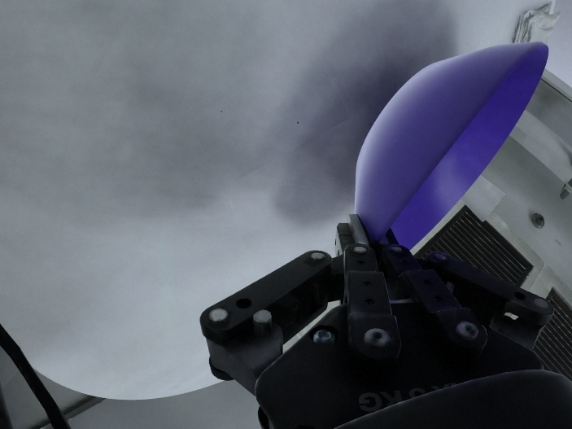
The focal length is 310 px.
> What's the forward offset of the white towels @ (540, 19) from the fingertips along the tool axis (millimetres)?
Ignoring sideways offset, the white towels @ (540, 19) is ahead of the fingertips along the approach axis by 187 millimetres.
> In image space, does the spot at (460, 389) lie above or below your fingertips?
In the camera image, the spot at (460, 389) is below the fingertips.
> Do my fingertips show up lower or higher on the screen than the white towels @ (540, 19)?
The fingertips are lower in the picture.
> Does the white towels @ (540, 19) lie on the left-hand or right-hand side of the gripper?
To line up with the white towels @ (540, 19), the gripper must shift right.
